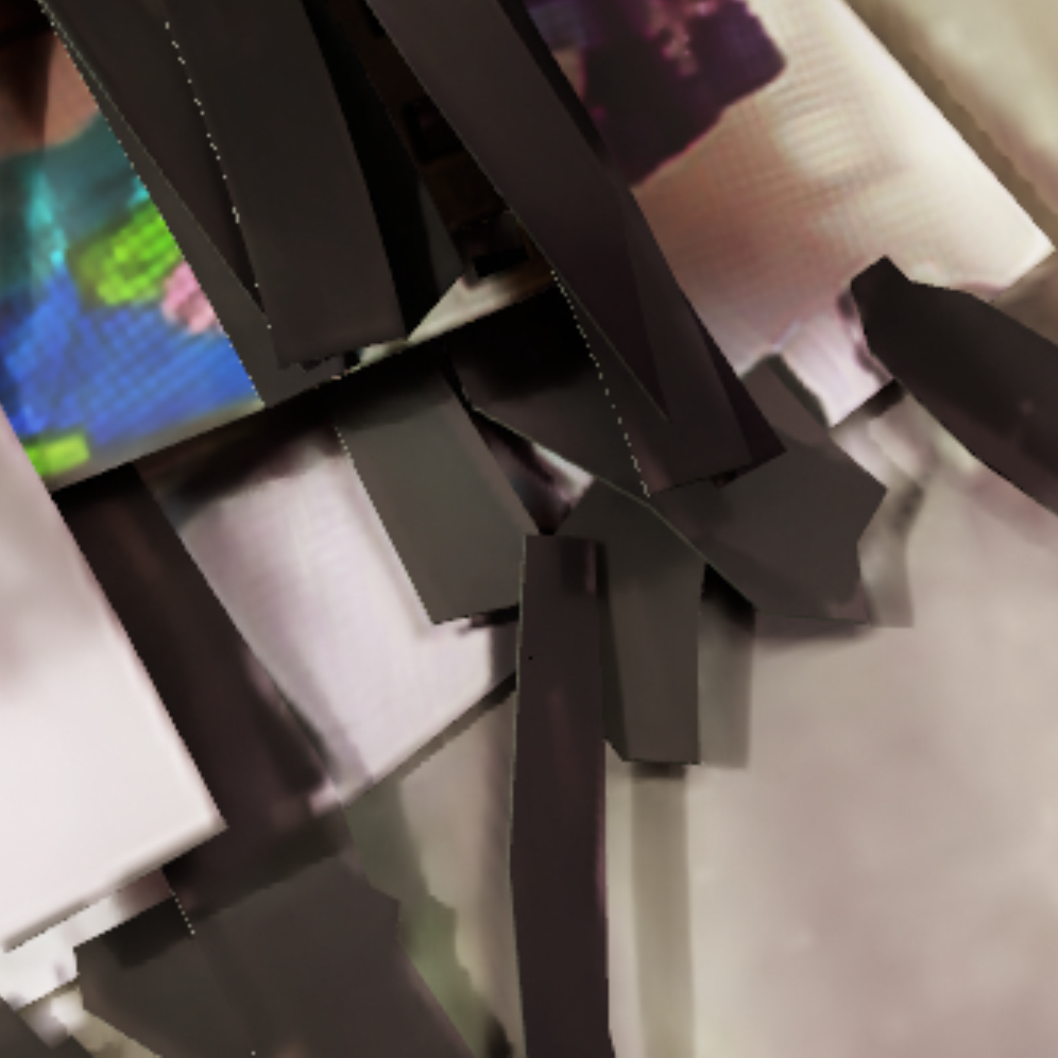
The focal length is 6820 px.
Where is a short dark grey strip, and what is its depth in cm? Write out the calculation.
Pixel: (403, 403)
Edges: (376, 515), (493, 458)
Apparent size = sqrt((493 - 376)^2 + (515 - 458)^2) = 130 px
Real size: about 1.2 cm
Distance from the camera = focal length * real size / apparent size = 6820 * 1.2 / 130 = 63.0 cm
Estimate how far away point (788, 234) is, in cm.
63.9
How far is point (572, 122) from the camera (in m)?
0.623
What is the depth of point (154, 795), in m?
0.610
